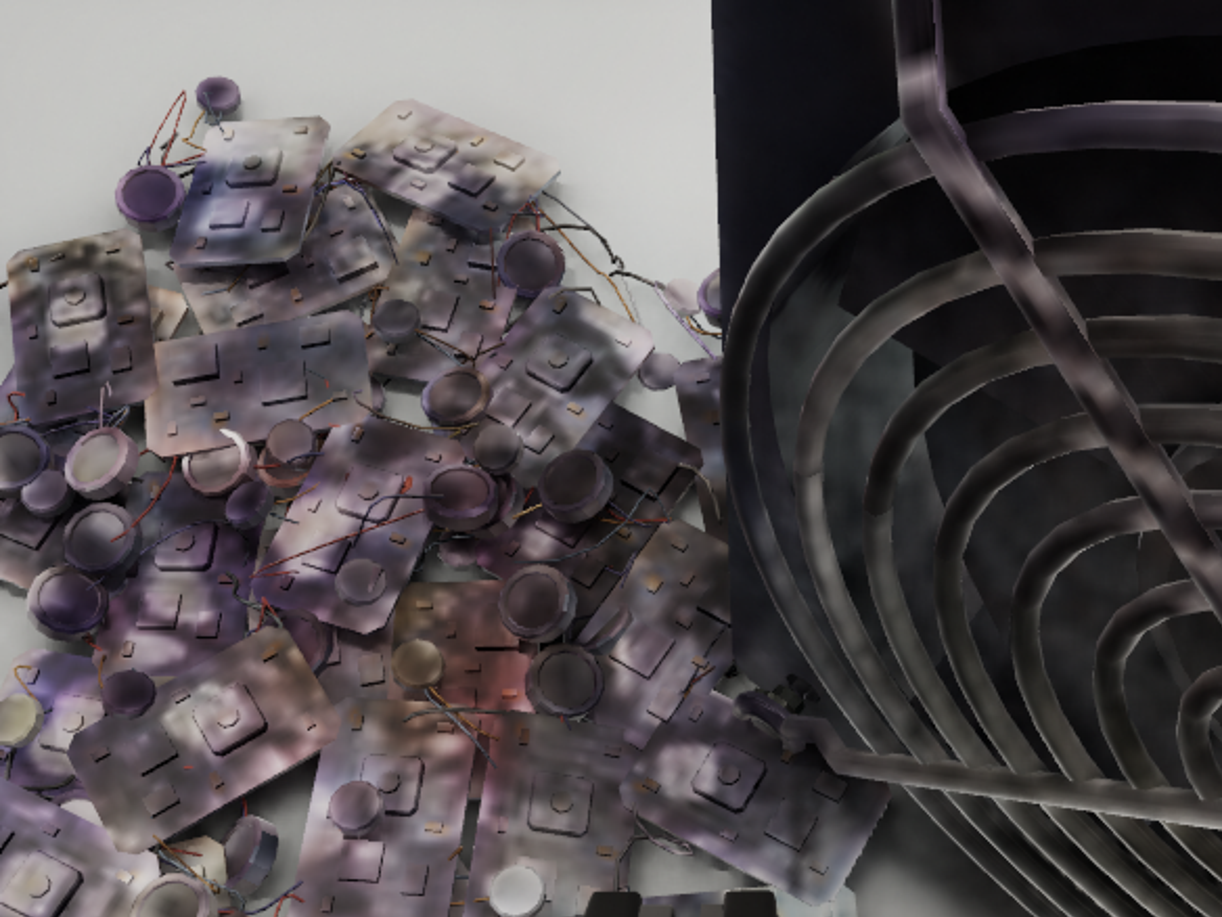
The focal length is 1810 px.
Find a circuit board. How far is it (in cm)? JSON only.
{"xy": [262, 719], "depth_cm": 18.3}
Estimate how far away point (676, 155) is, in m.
0.224
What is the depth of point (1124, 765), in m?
0.137
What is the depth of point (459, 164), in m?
0.218
